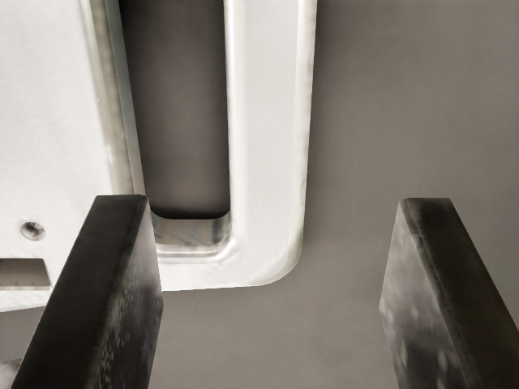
how far is the spot at pixel (25, 341) off the gripper centerline, left or right? [centimeters] A rough figure will do. Reply in plain English. The lateral shift required before the jaws line up with the spot at pixel (25, 341) is 9 centimeters left.
For this frame, decide whether the end effector is aligned with the spot at pixel (75, 91) to within 2 centimeters. No.
Is the separation between the spot at pixel (439, 52) and the tool tip below 5 centimeters? No.
